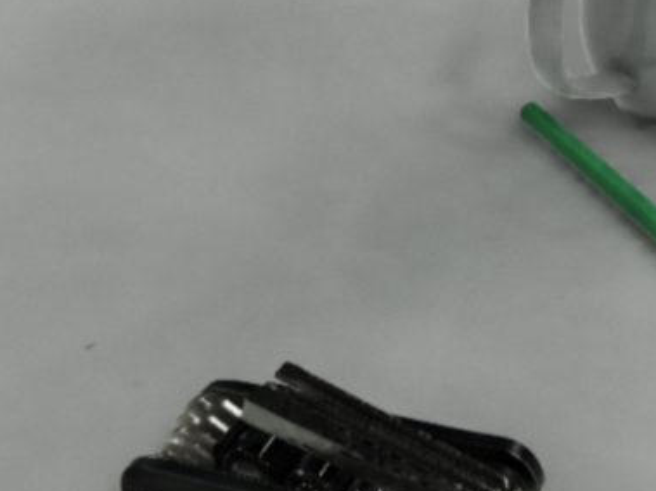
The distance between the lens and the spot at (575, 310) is 42.6 cm.
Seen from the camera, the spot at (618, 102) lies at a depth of 55.8 cm.
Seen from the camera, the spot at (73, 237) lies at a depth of 48.5 cm.
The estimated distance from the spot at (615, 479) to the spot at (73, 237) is 21.4 cm.
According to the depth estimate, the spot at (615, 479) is 35.1 cm from the camera.
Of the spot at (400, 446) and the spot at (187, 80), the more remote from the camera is the spot at (187, 80).
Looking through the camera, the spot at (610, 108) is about 56.5 cm away.
